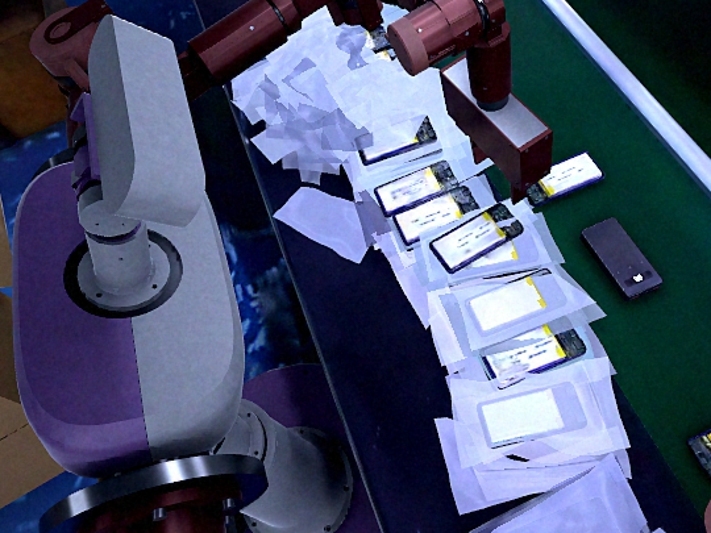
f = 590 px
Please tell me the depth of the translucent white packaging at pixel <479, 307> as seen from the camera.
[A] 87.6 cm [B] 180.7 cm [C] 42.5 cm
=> A
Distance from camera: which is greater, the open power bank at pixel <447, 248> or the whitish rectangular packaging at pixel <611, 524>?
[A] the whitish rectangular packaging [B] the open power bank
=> B
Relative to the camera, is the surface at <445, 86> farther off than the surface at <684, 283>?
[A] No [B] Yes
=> A
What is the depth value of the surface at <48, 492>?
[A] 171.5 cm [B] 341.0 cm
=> A
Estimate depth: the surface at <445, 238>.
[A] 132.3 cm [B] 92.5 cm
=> B
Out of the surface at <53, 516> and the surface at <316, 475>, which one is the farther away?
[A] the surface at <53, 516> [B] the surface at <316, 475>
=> B
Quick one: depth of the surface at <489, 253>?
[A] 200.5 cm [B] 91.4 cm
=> B
